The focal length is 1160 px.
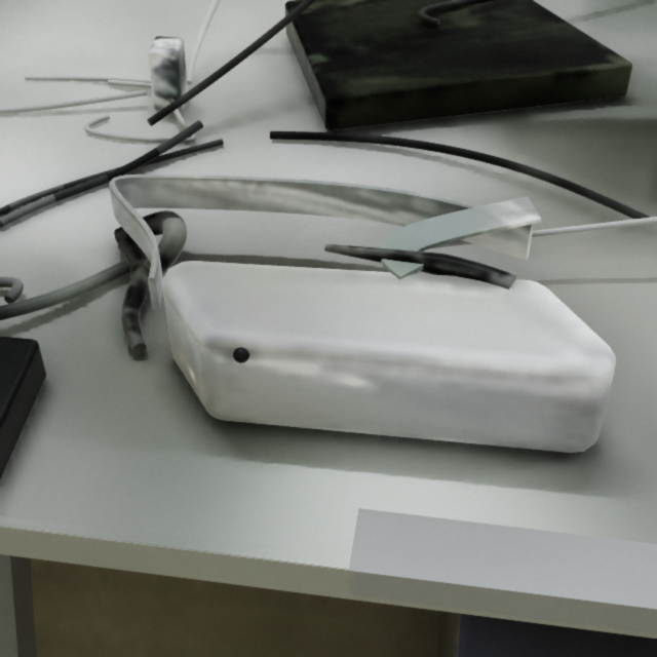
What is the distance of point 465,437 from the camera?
57.4 centimetres

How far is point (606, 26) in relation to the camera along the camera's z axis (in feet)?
2.837

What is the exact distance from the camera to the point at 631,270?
0.674 metres

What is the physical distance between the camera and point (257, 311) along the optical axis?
22.12 inches

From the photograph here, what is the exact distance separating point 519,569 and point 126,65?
1.583 ft

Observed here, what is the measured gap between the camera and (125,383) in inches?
24.14

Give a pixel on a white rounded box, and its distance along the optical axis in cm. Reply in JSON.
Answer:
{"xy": [406, 341], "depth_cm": 54.6}

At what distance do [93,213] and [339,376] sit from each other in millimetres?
238

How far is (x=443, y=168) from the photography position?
0.743 meters

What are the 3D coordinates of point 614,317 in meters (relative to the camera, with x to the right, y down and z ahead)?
(0.159, -0.006, 0.646)

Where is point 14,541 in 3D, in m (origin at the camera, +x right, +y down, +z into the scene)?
(-0.150, 0.102, 0.556)

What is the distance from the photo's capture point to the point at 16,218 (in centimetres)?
70.5

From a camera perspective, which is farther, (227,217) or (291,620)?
(291,620)

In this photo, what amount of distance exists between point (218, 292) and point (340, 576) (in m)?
0.150

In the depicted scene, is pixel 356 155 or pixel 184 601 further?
pixel 184 601

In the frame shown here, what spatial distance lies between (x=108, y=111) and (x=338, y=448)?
13.09 inches

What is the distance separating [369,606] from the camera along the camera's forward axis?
1.339m

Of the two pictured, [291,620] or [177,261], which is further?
[291,620]
